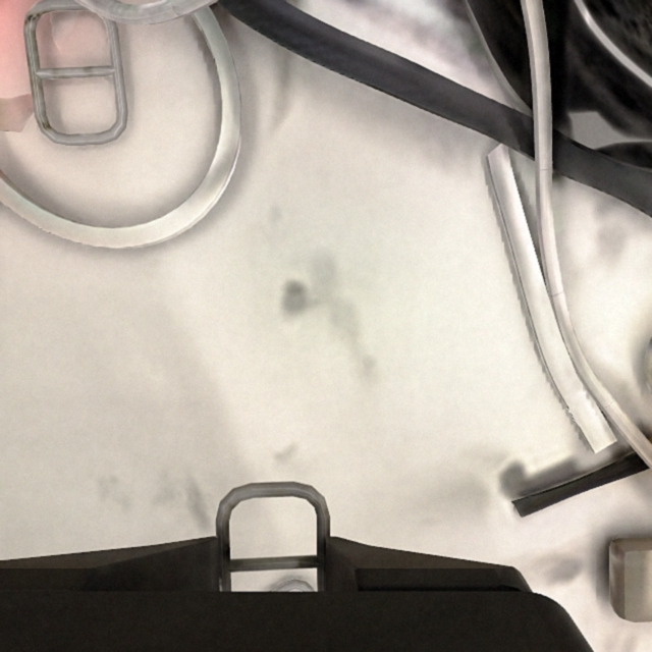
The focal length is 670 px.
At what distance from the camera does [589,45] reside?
0.168 meters

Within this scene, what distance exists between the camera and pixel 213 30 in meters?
0.177

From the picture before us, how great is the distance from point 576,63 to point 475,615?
0.491 feet

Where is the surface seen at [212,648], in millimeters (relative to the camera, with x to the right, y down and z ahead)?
(-11, 30, 62)

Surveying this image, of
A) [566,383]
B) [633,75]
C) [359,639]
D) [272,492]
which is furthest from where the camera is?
[566,383]

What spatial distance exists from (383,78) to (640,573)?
151 mm

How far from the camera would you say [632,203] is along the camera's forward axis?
0.597 feet

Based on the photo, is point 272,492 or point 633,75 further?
point 633,75

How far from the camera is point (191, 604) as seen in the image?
0.067 metres

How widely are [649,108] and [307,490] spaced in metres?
0.129

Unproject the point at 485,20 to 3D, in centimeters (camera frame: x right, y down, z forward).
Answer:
(4.2, -8.0, 17.5)

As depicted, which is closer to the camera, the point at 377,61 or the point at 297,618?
the point at 297,618

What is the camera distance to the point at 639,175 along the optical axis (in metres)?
0.183

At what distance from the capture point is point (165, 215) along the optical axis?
0.592 feet

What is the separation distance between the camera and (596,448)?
191 mm

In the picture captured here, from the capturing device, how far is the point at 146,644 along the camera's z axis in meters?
0.063
